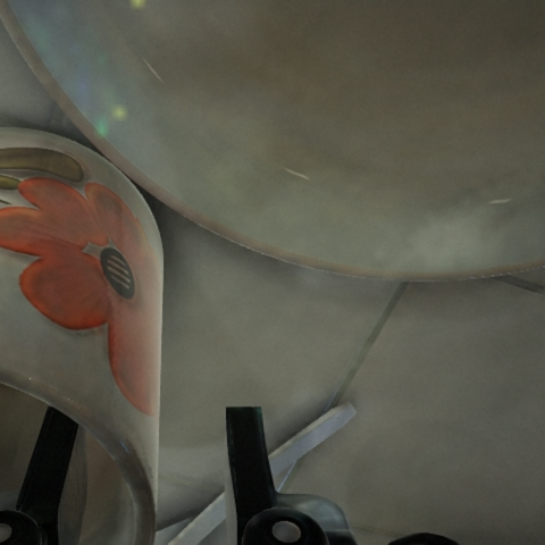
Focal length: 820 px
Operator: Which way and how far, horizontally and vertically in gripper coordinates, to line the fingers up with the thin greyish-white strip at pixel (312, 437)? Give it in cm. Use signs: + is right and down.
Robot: [4.8, 4.8]
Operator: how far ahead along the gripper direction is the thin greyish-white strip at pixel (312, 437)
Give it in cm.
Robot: 8.6
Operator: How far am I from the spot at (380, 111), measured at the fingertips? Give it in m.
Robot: 0.104
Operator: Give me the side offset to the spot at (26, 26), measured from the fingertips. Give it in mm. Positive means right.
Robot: -27
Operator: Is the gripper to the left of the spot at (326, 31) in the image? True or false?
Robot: true
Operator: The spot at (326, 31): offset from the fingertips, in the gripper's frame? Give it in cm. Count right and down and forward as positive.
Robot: [4.1, -8.0, 6.0]
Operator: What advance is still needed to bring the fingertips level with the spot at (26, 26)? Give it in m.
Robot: 0.033
